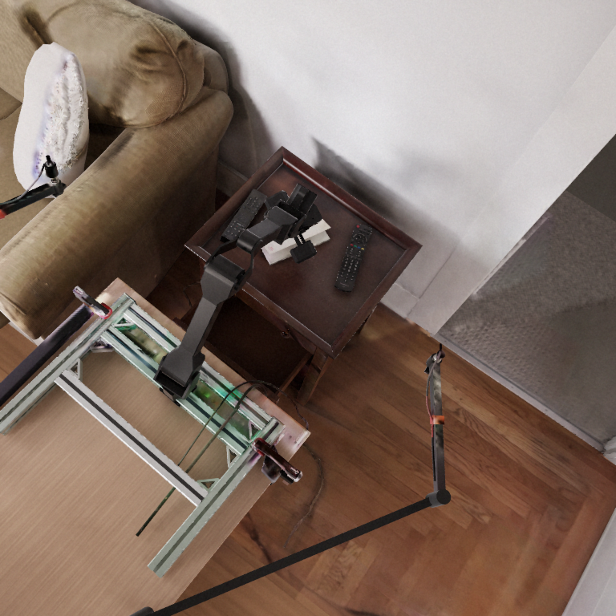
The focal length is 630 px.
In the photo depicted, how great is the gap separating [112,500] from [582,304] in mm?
1962

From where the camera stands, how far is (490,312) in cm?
248.6

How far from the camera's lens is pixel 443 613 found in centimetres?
206.4

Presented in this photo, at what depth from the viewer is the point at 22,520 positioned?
4.508 feet

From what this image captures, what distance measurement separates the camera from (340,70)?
1622 mm

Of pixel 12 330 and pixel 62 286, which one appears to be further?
pixel 12 330

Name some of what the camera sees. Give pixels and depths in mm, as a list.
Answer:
- black remote control (358, 251): 1752 mm

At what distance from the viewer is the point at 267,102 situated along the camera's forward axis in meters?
1.918

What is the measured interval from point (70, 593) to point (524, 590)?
149.2 cm

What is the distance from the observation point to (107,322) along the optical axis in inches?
59.97

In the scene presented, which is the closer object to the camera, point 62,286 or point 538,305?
point 62,286

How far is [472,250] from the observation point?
73.51 inches

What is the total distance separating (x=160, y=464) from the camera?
1416mm

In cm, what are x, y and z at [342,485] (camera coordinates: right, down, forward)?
(11.7, 61.0, 217.8)

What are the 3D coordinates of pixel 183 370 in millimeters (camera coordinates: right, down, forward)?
(-270, 136, 1375)

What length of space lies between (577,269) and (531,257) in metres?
0.195

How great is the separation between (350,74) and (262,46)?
0.943 feet

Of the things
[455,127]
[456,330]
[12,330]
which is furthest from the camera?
[456,330]
